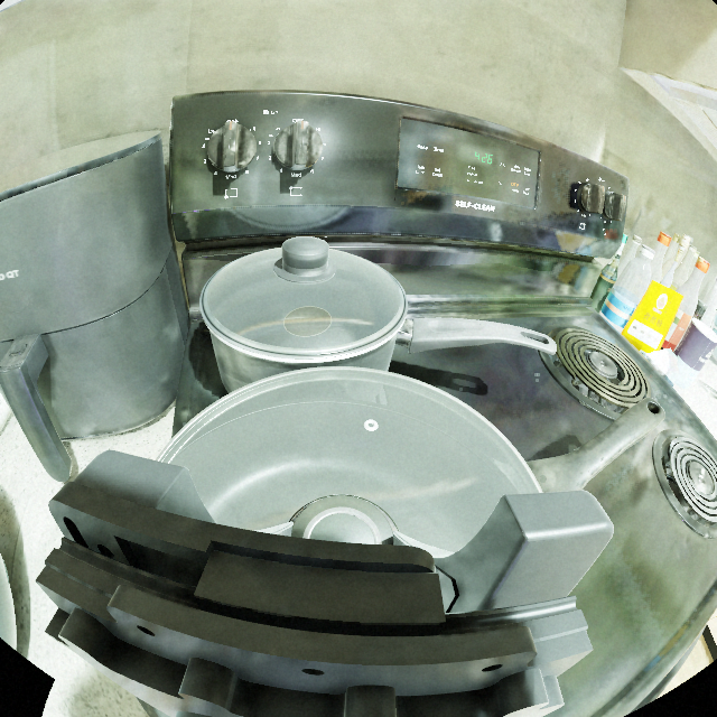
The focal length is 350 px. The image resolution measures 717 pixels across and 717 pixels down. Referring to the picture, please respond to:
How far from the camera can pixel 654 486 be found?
294mm

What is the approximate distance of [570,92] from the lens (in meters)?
0.430

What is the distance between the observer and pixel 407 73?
1.276 ft

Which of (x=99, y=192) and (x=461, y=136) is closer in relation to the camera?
(x=99, y=192)

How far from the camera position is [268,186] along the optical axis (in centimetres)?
34.1

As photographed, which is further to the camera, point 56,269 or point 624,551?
point 624,551

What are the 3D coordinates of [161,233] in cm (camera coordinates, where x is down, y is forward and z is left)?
(-13.5, 31.7, 21.2)

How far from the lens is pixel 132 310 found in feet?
0.894

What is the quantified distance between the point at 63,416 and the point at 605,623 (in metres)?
0.569

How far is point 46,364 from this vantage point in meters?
0.239

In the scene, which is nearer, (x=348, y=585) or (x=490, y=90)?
(x=348, y=585)

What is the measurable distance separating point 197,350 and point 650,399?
49.7cm

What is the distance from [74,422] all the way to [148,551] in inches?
14.92

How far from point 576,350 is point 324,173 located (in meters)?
0.443

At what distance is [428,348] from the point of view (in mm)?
311

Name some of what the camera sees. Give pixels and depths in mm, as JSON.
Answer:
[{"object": "air fryer", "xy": [68, 368], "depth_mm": 252}, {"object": "glass lid", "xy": [340, 291], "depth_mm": 285}]

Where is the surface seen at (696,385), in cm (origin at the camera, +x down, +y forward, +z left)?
(6.6, 55.3, -81.5)

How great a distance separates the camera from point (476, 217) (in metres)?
0.425
